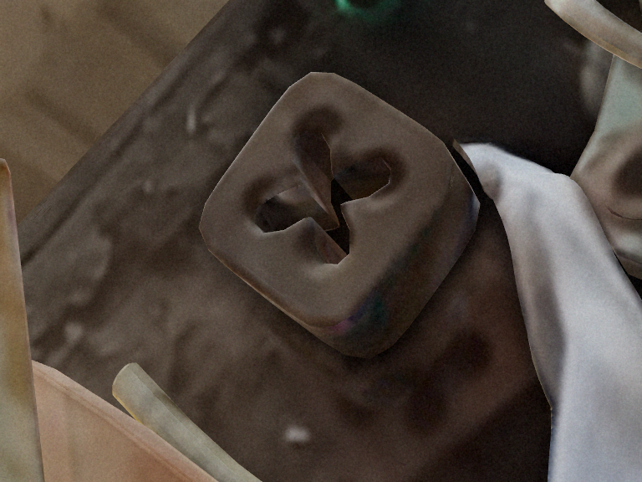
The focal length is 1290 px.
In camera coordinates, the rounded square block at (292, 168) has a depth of 266 millimeters.
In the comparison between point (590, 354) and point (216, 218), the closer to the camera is point (590, 354).
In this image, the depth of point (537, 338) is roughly 235 millimeters.
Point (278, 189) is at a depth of 266 millimeters.
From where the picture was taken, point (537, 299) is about 238 millimeters away.
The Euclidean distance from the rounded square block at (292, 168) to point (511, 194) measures 46 millimeters.
